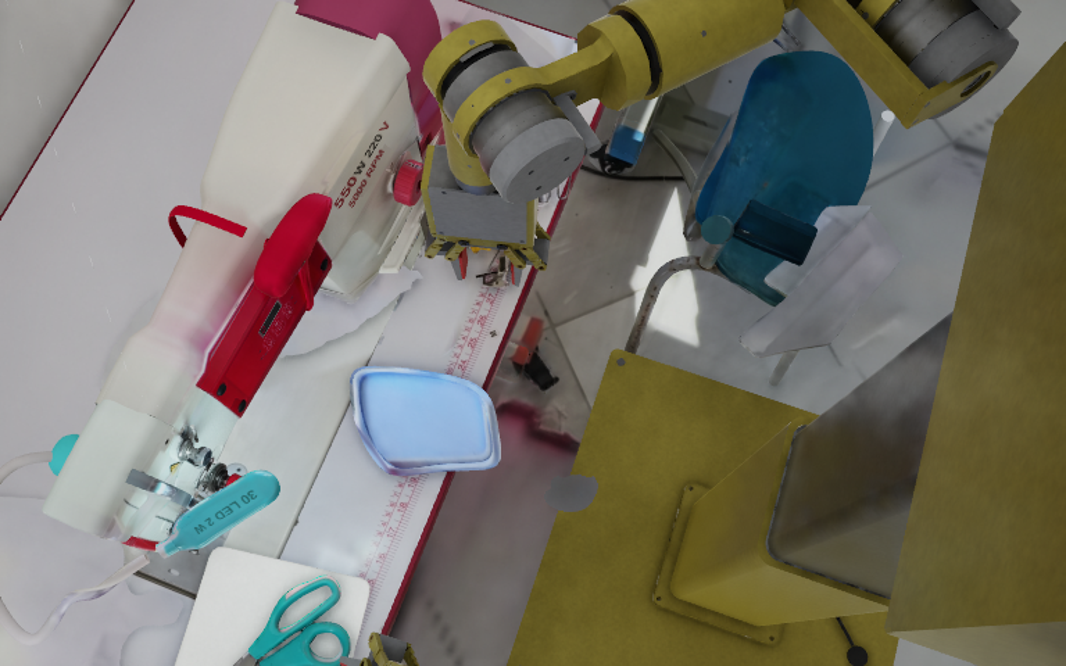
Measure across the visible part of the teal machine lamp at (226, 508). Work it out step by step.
True span ≈ 9.4 cm
Edge pixels: (158, 552), (276, 476)
Span in the image = √((276 − 158)² + (552 − 476)²) = 140 px
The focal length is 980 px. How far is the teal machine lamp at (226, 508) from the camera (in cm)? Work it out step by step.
Depth = focal length × true span ÷ span in the image = 980 × 9.4 ÷ 140 = 65.8 cm
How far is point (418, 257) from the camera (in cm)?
101.5
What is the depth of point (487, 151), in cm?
60.4
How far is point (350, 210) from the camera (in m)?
0.85
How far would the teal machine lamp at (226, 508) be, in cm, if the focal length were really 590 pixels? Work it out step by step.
Depth = focal length × true span ÷ span in the image = 590 × 9.4 ÷ 140 = 39.6 cm
